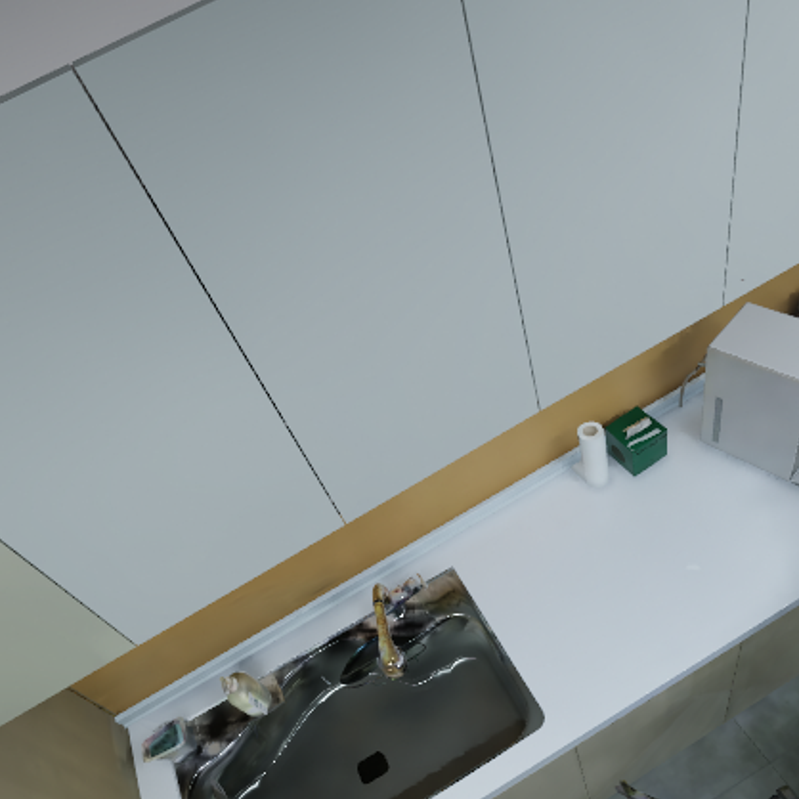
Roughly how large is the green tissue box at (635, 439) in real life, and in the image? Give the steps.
Real span ~ 15.9 cm
Edges: (615, 419), (657, 461)
Span in the image = sqrt((657 - 615)**2 + (461 - 419)**2) = 59 px
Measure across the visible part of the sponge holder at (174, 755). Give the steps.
Real span ~ 13.7 cm
Edges: (144, 762), (193, 730)
Span in the image = sqrt((193 - 144)**2 + (762 - 730)**2) = 59 px
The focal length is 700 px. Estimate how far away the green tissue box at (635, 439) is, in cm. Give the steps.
Distance from the camera = focal length * real span / span in the image = 700 * 15.9 / 59 = 188.6 cm
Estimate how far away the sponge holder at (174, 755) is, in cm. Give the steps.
Distance from the camera = focal length * real span / span in the image = 700 * 13.7 / 59 = 162.5 cm
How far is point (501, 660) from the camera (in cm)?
171.8
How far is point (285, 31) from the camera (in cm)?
73.1
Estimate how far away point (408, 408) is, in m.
1.143
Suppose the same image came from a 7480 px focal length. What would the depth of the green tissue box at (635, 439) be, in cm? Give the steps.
Distance from the camera = focal length * real span / span in the image = 7480 * 15.9 / 59 = 2015.8 cm
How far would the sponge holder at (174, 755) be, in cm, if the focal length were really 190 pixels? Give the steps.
Distance from the camera = focal length * real span / span in the image = 190 * 13.7 / 59 = 44.1 cm
